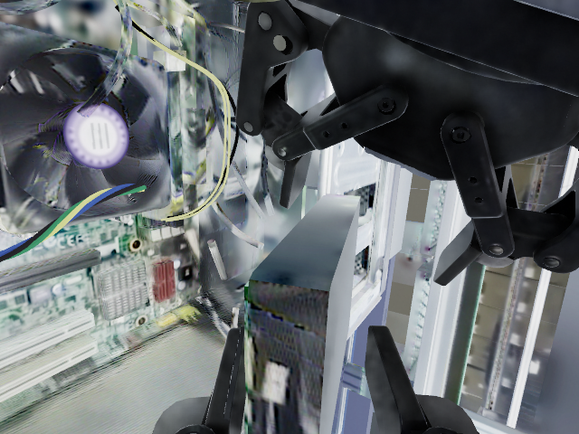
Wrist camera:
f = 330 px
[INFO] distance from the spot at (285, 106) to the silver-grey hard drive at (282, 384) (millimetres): 119
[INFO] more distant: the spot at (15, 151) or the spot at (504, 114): spot at (15, 151)
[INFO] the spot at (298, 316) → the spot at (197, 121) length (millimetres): 209
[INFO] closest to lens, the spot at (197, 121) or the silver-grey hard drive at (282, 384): silver-grey hard drive at (282, 384)
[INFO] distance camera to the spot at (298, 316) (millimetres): 97
